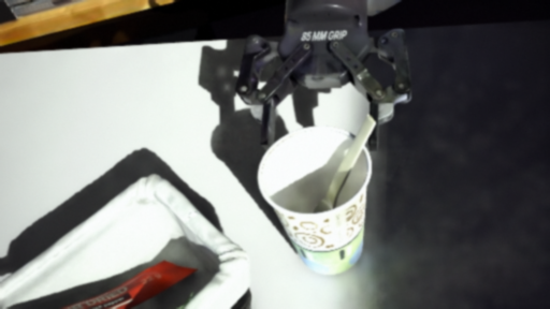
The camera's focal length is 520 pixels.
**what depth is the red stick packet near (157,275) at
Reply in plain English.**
465 mm.

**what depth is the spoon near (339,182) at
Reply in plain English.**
427 mm.

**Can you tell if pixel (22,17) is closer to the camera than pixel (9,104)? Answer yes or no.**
No

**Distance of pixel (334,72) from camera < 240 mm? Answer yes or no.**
No

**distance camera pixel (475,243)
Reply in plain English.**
460 mm or so.

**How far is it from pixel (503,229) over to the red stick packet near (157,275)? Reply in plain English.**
It's about 309 mm.

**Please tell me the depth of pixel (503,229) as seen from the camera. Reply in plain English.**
About 464 mm.

